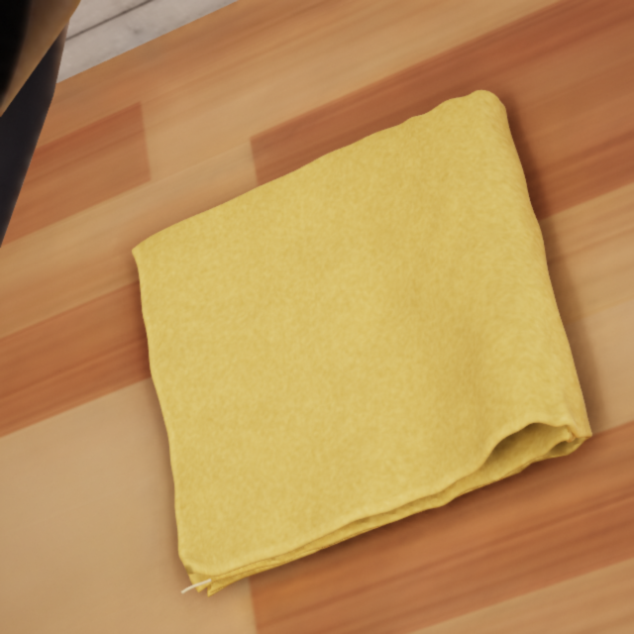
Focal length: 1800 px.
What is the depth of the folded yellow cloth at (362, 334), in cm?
45.0
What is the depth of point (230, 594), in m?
0.420
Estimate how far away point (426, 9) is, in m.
0.472
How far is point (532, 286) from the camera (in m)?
0.403
